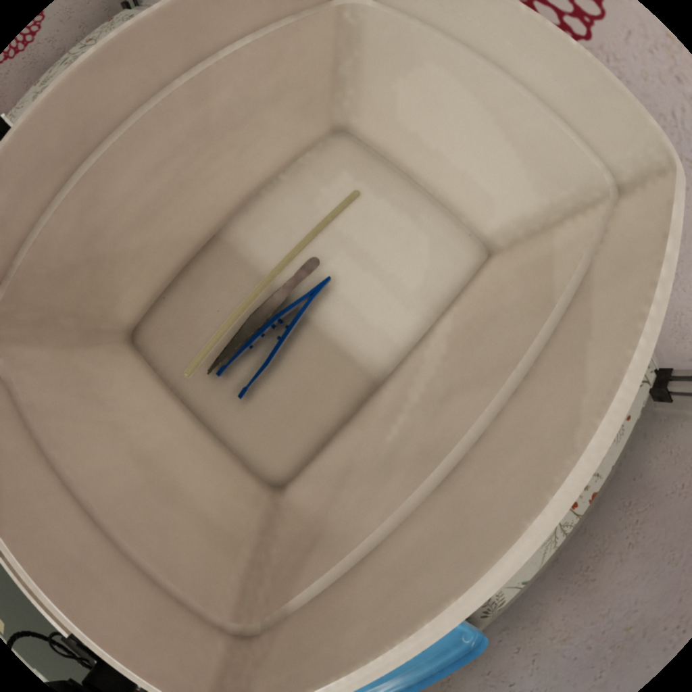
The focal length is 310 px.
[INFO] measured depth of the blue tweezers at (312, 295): 216 mm
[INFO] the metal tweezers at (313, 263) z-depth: 224 mm
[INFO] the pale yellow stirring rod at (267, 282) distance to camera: 217 mm
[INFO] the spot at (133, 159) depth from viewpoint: 115 mm
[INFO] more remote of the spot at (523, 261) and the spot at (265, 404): The spot at (265, 404)
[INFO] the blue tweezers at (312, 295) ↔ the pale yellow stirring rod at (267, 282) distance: 35 mm
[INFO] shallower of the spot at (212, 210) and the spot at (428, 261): The spot at (212, 210)
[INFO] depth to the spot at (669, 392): 247 mm
